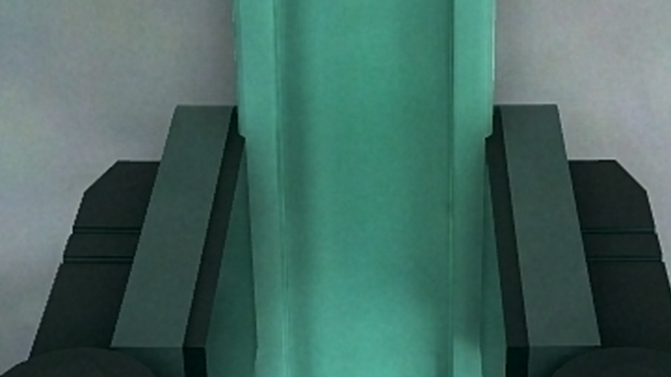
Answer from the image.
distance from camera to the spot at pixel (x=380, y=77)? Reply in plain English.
5.5 in.
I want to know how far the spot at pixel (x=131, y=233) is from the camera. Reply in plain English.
5.4 in from the camera.
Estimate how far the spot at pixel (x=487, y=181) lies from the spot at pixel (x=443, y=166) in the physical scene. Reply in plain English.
Best guess: 0.4 in.
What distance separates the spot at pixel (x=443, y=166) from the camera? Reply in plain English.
The spot at pixel (x=443, y=166) sits about 5.7 in away.
